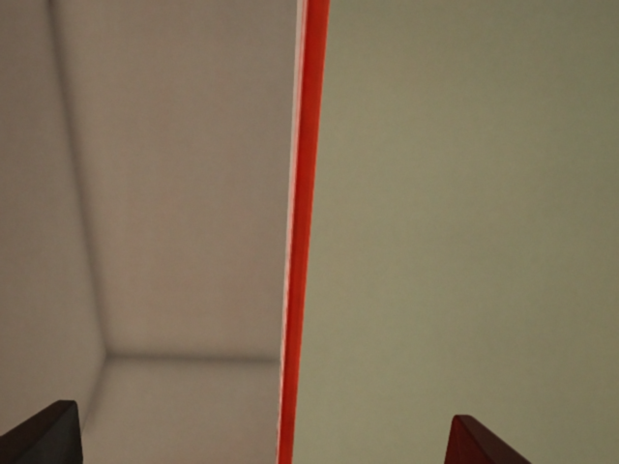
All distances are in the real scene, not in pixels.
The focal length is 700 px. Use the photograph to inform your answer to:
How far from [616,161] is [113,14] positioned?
113.2 cm

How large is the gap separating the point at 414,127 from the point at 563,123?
0.884ft

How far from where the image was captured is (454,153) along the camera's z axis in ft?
4.043

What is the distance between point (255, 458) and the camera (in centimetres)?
37.8

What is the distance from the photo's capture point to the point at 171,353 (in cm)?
43.4

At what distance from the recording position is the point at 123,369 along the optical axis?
0.425m

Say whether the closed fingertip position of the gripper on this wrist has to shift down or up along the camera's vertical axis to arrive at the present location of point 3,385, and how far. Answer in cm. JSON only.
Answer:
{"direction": "down", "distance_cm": 2.6}

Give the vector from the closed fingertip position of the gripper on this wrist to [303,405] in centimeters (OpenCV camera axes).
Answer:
(-0.3, 25.5, 105.4)

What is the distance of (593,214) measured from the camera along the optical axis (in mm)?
1237

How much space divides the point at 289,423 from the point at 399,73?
1.184 m

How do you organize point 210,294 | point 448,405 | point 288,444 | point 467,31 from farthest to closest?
point 467,31 → point 448,405 → point 210,294 → point 288,444

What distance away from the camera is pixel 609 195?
1242 millimetres

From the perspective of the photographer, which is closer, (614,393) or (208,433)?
(208,433)

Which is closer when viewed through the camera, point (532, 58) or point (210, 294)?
point (210, 294)

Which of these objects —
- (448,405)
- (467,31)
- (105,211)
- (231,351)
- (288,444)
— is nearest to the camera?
(288,444)

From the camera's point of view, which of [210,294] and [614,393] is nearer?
[210,294]

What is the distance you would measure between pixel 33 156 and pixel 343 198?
3.060ft

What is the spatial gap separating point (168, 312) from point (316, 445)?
0.813 meters

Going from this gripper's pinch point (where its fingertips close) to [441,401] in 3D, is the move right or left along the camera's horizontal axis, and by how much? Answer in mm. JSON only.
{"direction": "right", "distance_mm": 229}

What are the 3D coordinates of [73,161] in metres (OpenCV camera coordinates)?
(-0.119, -0.035, 0.354)

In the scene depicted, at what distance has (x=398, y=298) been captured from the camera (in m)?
1.198

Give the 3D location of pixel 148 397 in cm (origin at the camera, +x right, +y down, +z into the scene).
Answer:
(-9.4, 9.6, 40.8)

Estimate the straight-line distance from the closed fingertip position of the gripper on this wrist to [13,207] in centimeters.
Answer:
19.9

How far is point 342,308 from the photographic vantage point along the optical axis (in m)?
1.190

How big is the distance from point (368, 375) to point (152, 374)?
2.615 ft

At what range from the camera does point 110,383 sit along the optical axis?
0.416m

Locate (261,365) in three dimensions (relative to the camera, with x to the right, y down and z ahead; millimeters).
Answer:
(-30, 83, 433)
